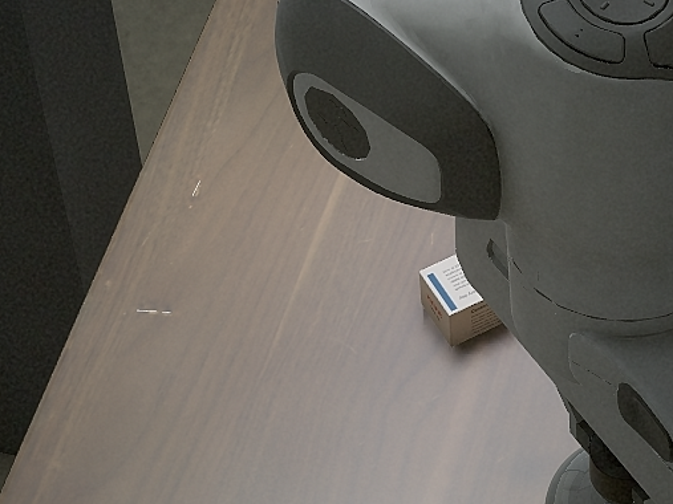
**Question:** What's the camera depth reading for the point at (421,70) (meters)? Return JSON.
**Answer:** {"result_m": 1.05}

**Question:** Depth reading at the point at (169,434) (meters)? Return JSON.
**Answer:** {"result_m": 1.60}

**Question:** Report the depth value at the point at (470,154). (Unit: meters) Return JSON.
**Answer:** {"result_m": 1.06}

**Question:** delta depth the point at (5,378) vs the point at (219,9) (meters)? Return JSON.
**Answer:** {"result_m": 0.77}

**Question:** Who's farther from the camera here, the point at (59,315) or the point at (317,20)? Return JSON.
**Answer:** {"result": "point at (59,315)"}

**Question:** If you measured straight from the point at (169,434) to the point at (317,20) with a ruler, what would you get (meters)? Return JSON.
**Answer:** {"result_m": 0.56}

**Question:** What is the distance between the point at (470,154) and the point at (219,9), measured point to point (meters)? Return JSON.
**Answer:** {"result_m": 0.74}

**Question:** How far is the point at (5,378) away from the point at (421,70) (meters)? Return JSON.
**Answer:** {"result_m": 1.53}

